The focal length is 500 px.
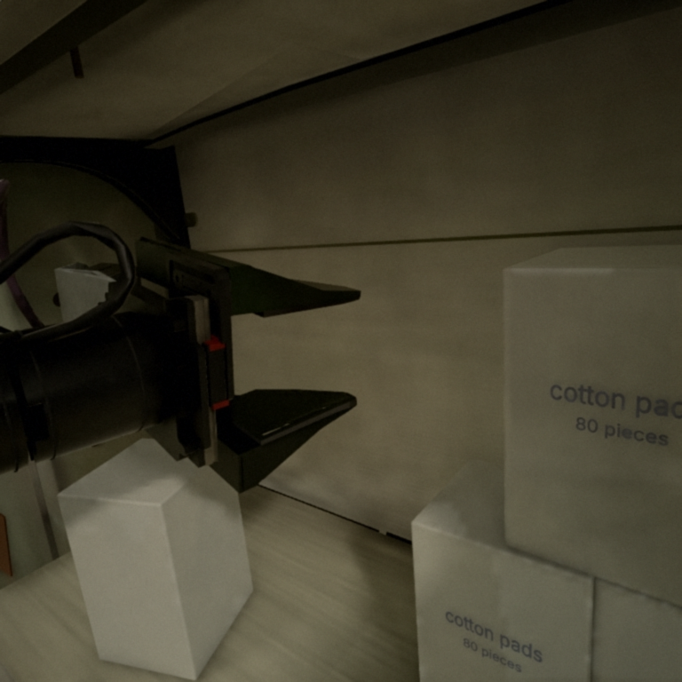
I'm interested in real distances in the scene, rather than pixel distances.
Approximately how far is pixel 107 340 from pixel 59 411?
1.36 inches

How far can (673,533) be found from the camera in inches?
8.45

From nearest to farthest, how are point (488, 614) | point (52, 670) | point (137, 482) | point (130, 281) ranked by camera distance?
1. point (130, 281)
2. point (488, 614)
3. point (137, 482)
4. point (52, 670)

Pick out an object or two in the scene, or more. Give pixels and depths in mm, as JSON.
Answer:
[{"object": "white box", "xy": [146, 565], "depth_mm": 355}]

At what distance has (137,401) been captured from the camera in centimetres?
21.9

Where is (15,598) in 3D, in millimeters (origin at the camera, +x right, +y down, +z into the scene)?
(-311, 246, 480)

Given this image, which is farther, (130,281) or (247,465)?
(247,465)

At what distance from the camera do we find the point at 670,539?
0.22m

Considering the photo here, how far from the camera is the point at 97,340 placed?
0.699 ft

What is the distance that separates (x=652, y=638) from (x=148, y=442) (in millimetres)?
377

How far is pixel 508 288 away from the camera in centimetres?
23.4

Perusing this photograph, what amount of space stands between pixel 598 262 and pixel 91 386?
0.737 feet

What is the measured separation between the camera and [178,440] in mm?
230

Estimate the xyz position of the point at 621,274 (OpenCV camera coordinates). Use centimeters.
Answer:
(11.4, -2.7, 20.4)

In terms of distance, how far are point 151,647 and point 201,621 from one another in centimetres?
4.1

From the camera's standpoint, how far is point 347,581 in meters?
0.46

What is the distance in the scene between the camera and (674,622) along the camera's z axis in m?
0.22

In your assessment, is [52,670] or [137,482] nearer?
[137,482]
